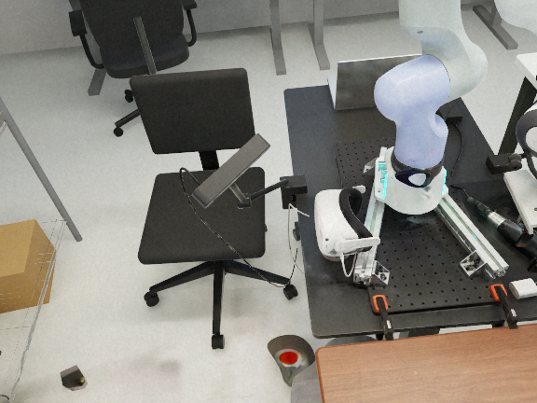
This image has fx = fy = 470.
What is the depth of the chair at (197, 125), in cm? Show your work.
True size ≈ 40.6 cm
Edges: (146, 132), (253, 118)
Size in the image = √((253 - 146)² + (132 - 118)²) = 108 px
Distance = focal length · true size / size in the image = 470 · 40.6 / 108 = 176.7 cm
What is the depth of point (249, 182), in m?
1.823
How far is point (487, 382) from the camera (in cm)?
91.1
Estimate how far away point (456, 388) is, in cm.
90.6
